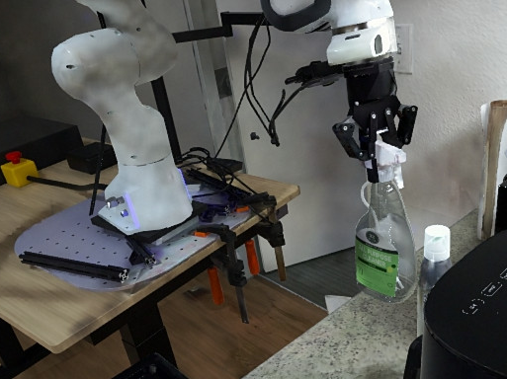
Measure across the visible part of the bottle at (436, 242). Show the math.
True span ~ 5.0 cm
Edge pixels: (436, 225), (436, 260)
Span in the image = 260 - 225 = 35 px
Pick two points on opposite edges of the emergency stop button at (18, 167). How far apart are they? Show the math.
True span ~ 9.9 cm
Edge pixels: (12, 152), (26, 185)
Span in the image = sqrt((26 - 12)**2 + (185 - 152)**2) = 36 px
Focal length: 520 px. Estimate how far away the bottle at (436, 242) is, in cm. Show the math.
Depth = focal length * true span / span in the image = 520 * 5.0 / 35 = 74.3 cm
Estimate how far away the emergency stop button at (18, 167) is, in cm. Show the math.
Depth = focal length * true span / span in the image = 520 * 9.9 / 36 = 143.0 cm
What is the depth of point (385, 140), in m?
0.802
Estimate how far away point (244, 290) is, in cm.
256.1
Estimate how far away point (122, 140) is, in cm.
101.3
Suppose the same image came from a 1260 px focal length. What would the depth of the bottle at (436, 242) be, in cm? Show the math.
Depth = focal length * true span / span in the image = 1260 * 5.0 / 35 = 180.0 cm
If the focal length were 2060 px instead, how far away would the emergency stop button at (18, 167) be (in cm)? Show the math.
Depth = focal length * true span / span in the image = 2060 * 9.9 / 36 = 566.5 cm
